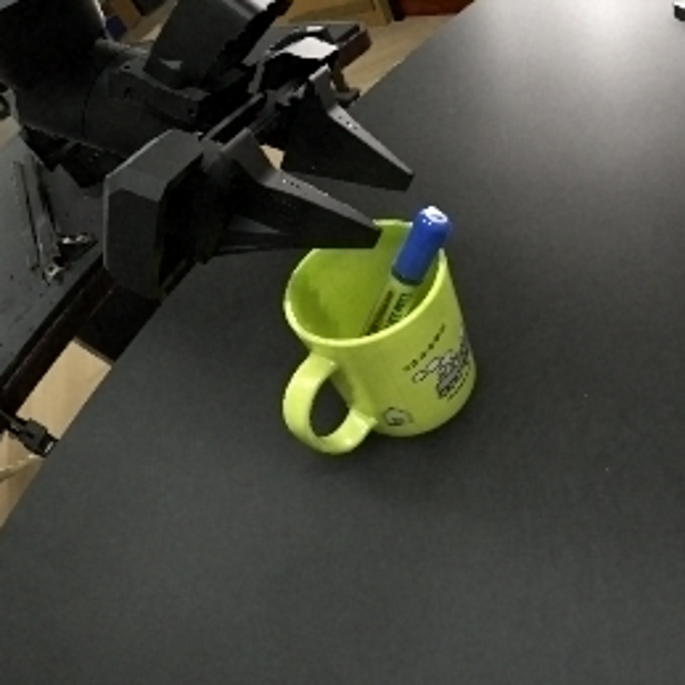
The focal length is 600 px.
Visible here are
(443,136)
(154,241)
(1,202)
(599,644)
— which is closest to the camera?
(154,241)

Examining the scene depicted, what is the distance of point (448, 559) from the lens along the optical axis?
298 millimetres

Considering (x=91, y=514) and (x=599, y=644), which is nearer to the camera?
(x=599, y=644)

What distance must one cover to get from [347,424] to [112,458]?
20.2cm

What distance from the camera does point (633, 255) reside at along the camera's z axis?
0.377 m

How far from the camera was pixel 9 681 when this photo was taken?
1.139 ft

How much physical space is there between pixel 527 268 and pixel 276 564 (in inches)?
10.00

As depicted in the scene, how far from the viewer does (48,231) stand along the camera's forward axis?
0.538 meters

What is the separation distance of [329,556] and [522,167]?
1.107 feet

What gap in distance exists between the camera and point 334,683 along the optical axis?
27.6cm

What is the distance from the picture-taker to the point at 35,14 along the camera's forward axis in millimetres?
197

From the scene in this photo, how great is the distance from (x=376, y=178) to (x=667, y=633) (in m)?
0.270

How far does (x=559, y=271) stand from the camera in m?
0.389

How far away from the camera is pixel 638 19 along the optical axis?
1.889 ft

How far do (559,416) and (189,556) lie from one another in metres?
0.243

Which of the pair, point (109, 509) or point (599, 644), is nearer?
point (599, 644)

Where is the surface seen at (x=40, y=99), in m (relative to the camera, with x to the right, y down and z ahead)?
(-0.149, -0.130, 0.265)

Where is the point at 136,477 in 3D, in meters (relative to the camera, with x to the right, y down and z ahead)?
(-0.150, 0.093, 0.411)

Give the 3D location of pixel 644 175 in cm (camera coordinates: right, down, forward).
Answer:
(22.7, -14.0, 42.0)

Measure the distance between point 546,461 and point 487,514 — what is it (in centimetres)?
4.4

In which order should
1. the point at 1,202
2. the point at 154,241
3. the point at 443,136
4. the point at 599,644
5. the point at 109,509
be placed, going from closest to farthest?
the point at 154,241 → the point at 599,644 → the point at 109,509 → the point at 443,136 → the point at 1,202

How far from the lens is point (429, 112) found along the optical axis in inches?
21.99

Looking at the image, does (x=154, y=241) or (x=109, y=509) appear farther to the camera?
(x=109, y=509)
